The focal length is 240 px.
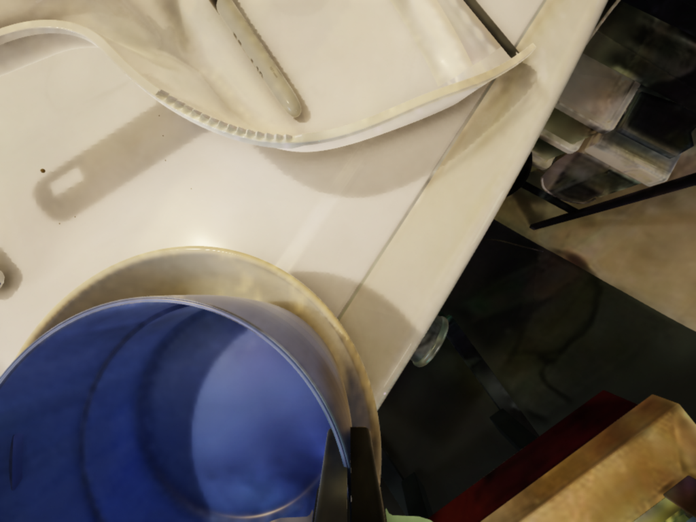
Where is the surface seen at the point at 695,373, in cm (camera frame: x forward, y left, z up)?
(109.7, -161.0, -52.1)

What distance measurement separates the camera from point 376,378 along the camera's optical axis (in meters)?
0.133

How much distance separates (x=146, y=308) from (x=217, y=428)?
0.217ft

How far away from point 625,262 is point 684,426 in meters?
1.293

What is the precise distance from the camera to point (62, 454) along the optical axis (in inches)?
3.27

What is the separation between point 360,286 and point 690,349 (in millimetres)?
1909

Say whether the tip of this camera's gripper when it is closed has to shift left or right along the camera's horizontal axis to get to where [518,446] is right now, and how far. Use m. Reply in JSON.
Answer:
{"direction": "right", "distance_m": 0.590}

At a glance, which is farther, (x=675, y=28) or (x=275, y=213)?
(x=675, y=28)

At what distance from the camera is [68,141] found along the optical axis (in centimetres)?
15.2

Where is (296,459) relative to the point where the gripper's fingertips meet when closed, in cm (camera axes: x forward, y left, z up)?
(2.9, 2.3, -2.4)

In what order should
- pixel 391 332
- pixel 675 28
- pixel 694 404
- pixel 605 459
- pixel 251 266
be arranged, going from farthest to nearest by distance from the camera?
pixel 694 404
pixel 675 28
pixel 605 459
pixel 391 332
pixel 251 266

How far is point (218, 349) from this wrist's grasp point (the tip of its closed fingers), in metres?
0.073

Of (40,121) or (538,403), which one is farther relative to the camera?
(538,403)

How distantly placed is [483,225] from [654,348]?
5.640ft

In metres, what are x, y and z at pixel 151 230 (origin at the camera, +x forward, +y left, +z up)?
(0.146, 0.121, 0.019)

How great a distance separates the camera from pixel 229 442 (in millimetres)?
106

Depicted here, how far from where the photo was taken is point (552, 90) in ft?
0.487

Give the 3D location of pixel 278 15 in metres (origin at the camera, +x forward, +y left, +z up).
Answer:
(0.155, 0.046, 0.161)

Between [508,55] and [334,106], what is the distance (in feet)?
0.362

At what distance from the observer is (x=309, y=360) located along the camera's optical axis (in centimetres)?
6.8

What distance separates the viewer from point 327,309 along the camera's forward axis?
0.085 meters

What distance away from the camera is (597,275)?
3.774 feet

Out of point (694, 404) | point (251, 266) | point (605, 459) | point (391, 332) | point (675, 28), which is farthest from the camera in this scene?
point (694, 404)

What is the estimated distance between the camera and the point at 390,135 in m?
0.147

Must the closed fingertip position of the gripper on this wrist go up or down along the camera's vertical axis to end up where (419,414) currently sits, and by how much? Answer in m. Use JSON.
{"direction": "down", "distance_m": 0.651}

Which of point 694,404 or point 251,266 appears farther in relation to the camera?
point 694,404

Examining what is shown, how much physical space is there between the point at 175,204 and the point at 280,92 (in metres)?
0.093
